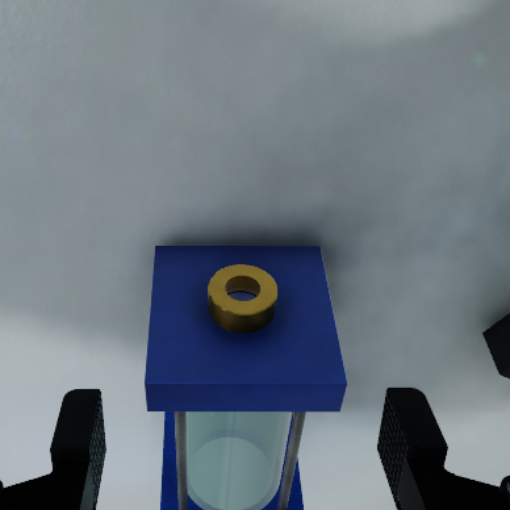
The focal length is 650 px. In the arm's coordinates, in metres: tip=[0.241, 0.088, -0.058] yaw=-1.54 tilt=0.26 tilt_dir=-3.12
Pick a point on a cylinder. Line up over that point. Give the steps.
Cylinder: pixel (225, 366)
Where the gripper would land: (242, 399)
Gap right in the image ≈ -0.004 m
Gap up in the image ≈ 0.006 m
Image right, in the arm's axes = (cos(yaw), sin(yaw)) = (cos(-1.54), sin(-1.54)) = (0.031, -1.000)
Image up, in the arm's axes = (-sin(yaw), cos(yaw)) = (1.000, 0.031)
Move = gap right · image right + gap up · image up = -0.004 · (0.031, -1.000) + 0.006 · (1.000, 0.031) = (0.006, 0.004) m
Goal = tip + move = (0.241, 0.088) + (0.006, 0.004) = (0.247, 0.092) m
Distance to move = √(0.006² + 0.004²) = 0.007 m
Lined up already (within 0.02 m)? 0.007 < 0.02, so yes
